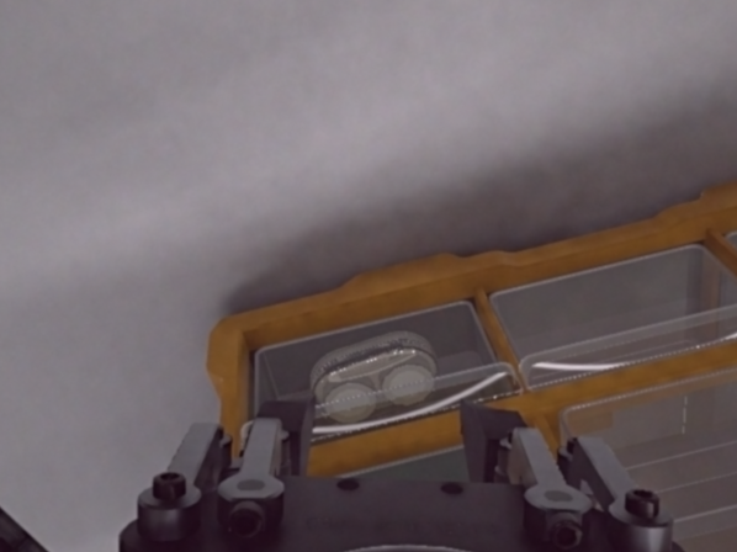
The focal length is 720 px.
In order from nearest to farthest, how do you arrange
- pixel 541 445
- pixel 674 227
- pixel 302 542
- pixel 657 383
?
1. pixel 302 542
2. pixel 541 445
3. pixel 657 383
4. pixel 674 227

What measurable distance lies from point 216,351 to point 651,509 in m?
0.260

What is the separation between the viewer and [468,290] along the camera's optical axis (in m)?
0.361

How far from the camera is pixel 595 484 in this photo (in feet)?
0.444

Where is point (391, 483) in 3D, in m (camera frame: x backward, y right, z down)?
(-0.140, 0.004, 0.040)

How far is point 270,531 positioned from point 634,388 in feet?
0.660

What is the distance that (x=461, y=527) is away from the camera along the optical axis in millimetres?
122

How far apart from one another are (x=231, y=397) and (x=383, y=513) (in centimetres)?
19.9

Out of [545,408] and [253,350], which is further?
[253,350]

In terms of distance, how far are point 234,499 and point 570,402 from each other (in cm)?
19.3

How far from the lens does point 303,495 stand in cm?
13.3

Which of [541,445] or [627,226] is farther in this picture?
[627,226]

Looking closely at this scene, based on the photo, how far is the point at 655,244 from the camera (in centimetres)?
36.1

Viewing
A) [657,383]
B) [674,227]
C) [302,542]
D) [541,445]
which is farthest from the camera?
[674,227]

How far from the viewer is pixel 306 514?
0.125 metres

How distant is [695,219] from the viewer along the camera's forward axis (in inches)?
14.05

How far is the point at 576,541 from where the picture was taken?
11.4 centimetres

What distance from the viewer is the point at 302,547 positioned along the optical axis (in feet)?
0.373

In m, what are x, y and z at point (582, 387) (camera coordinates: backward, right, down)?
(-0.285, 0.085, 0.044)

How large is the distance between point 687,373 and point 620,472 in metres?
0.166

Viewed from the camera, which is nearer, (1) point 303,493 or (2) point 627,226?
(1) point 303,493

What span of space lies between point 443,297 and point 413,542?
248mm

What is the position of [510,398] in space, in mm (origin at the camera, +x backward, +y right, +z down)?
(-288, 57, 49)
